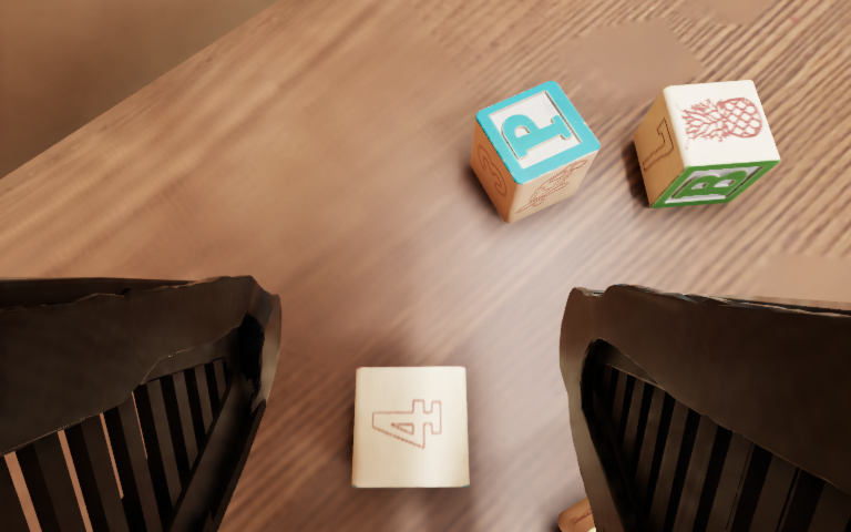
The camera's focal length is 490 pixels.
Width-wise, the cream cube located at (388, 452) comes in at 2.9 cm.
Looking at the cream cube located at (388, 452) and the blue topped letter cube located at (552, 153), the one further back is the blue topped letter cube.
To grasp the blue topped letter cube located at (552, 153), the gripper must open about 4.2 cm.
